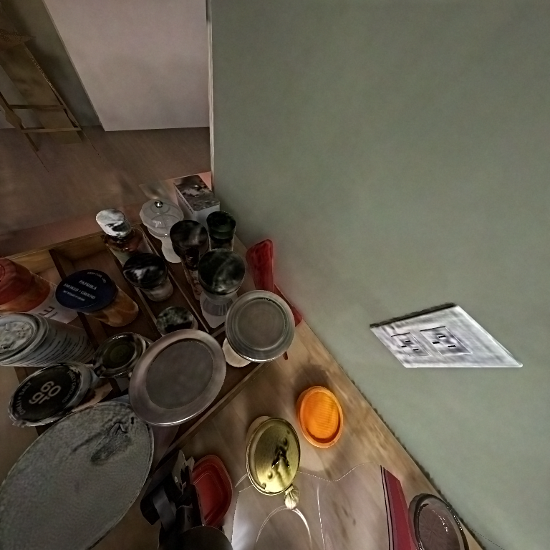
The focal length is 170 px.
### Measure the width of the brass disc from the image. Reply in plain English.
Probably around 5.7 centimeters.

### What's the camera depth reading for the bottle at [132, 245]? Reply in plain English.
Around 24.1 centimeters.

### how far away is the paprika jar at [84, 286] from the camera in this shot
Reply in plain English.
Looks like 20.5 centimeters.

